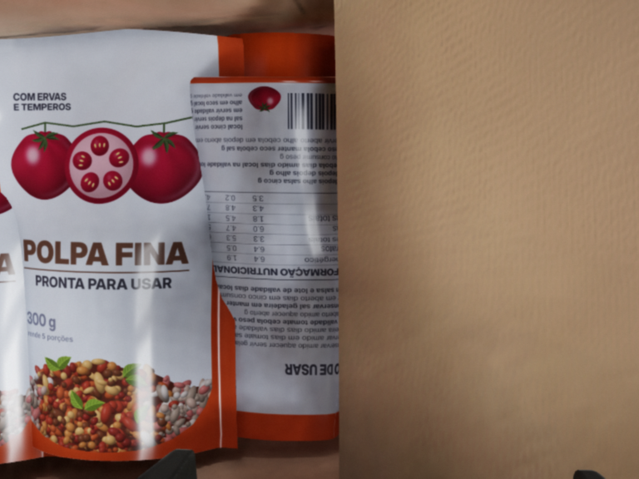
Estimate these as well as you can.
The spot at (217,111) and the spot at (545,441) differ in depth, and the closer of them is the spot at (545,441).
The spot at (107,245) is at a depth of eleven inches.
The distance from the spot at (6,303) to the spot at (132,190) is three inches.
The z-distance from the camera to the spot at (132,190) is twelve inches.
The estimated distance from the spot at (545,441) to the spot at (217,111) is seven inches.
In this image, the depth of the spot at (257,458) is roughly thirteen inches.
